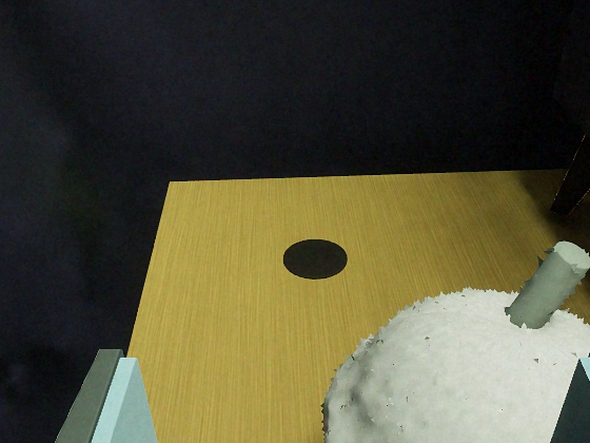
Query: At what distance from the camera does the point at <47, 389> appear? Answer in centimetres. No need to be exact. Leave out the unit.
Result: 91
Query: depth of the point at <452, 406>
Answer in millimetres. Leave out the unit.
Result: 226
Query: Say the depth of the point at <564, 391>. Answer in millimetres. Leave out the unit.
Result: 222
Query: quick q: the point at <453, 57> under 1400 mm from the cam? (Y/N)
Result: Y
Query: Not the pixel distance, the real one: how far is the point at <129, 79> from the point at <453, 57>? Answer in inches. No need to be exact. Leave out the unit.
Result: 14
